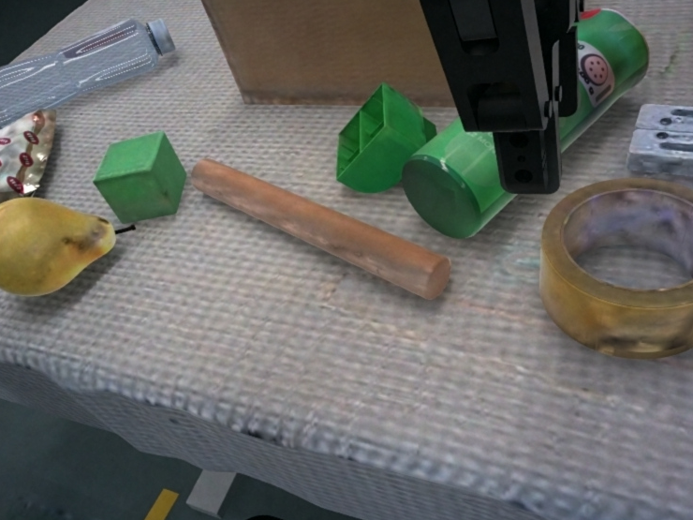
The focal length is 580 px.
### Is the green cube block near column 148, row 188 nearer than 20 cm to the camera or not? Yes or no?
No.

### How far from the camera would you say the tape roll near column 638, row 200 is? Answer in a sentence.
Judging by eye, the tape roll near column 638, row 200 is 34.2 cm from the camera.

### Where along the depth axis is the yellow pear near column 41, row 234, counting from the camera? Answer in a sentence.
From where the picture was taken, the yellow pear near column 41, row 234 is about 41.9 cm away.

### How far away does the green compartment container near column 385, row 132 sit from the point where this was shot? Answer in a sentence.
In this image, the depth of the green compartment container near column 385, row 132 is roughly 41.6 cm.

